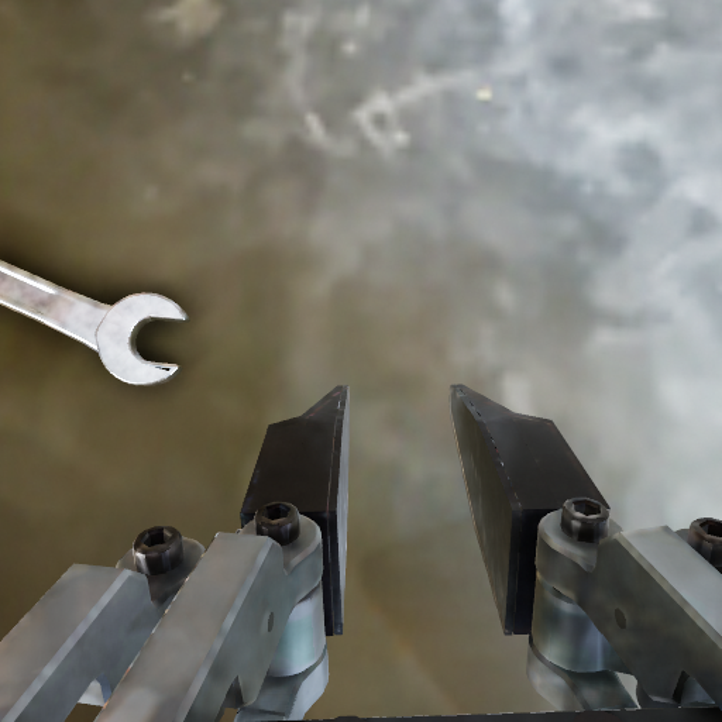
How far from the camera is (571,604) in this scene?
70 mm

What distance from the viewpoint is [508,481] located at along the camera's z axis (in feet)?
0.28

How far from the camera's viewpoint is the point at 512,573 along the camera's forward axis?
0.08 metres

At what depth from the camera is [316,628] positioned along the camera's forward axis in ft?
0.24

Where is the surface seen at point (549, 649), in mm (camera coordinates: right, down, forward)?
(23, 35, 74)

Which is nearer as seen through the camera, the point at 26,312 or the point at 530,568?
the point at 530,568

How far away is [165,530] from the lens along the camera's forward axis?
0.225ft

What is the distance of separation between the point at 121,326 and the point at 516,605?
181 millimetres

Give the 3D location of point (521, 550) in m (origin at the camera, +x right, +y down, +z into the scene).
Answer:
(0.021, 0.025, 0.081)

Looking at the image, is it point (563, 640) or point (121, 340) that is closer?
point (563, 640)

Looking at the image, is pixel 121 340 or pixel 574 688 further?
pixel 121 340

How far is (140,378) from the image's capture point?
0.22 meters

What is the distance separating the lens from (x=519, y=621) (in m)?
0.09

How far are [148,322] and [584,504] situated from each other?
19.0 centimetres

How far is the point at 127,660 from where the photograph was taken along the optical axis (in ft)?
0.19

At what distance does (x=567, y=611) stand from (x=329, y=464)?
37 millimetres

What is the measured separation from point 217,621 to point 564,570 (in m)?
0.04
